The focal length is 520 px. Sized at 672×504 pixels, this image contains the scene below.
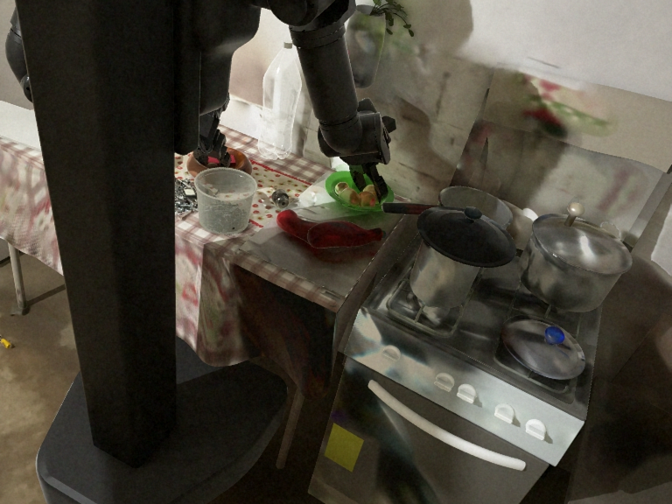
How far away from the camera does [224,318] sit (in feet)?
4.475

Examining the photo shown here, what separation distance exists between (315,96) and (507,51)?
0.616 m

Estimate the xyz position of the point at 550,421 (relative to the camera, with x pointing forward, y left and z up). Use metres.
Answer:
(1.024, -0.421, -0.332)

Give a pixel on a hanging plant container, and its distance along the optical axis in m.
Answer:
(363, 31), 1.312 m

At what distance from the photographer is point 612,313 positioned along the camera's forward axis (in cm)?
151.2

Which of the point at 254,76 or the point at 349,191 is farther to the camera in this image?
the point at 254,76

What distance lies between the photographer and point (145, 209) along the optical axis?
92.0 centimetres

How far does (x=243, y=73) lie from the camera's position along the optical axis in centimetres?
165.4

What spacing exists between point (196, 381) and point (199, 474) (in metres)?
0.292

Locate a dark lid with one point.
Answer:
(444, 234)

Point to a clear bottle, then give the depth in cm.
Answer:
(284, 99), 151.7 cm

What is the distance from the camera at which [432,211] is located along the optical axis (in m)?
1.132

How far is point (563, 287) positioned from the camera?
1173 millimetres

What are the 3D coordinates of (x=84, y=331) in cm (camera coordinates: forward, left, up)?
(107.0, 51.5, -16.2)

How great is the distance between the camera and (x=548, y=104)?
128.5 cm

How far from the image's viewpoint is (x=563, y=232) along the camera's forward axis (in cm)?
120.5

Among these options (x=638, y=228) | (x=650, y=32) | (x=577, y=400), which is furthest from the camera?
(x=638, y=228)

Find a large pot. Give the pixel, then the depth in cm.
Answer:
(546, 267), 118.3 cm

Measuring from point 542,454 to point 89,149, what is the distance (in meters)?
1.005

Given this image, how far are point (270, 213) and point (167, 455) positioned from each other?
2.255 ft

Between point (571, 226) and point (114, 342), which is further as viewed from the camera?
point (571, 226)
